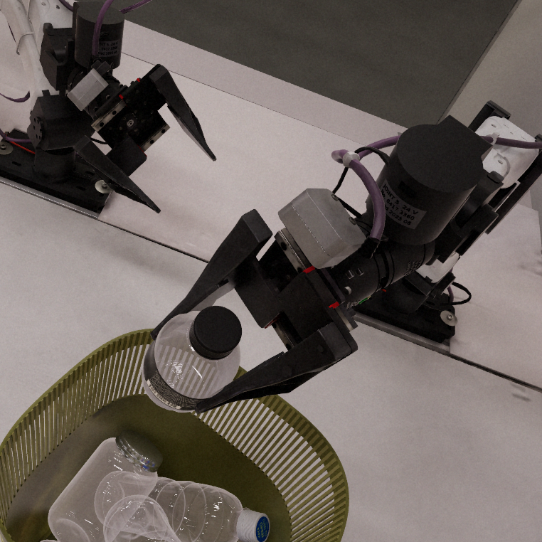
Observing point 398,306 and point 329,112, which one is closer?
point 398,306

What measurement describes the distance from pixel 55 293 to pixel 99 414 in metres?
0.35

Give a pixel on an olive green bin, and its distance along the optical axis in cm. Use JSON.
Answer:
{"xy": [205, 459], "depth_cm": 68.6}

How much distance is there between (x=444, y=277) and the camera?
100.7 cm

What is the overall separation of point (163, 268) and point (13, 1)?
456 millimetres

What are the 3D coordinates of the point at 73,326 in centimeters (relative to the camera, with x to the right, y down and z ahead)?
(-27.8, 7.8, 90.4)

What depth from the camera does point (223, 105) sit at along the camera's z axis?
4.411 feet

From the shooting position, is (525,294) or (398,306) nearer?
(398,306)

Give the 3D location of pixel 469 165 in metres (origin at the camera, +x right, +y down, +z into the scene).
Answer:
(0.125, -0.067, 0.435)

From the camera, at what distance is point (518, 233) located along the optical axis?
138.8cm

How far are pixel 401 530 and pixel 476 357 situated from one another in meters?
0.36

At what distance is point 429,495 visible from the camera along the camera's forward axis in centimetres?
92.7

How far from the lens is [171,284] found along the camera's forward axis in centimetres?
101.1

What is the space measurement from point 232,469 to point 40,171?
0.60 metres

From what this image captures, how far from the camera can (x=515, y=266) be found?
4.314 ft

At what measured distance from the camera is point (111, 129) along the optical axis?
79.2cm

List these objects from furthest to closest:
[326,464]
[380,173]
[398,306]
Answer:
1. [398,306]
2. [326,464]
3. [380,173]

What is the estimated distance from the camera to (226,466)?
672mm
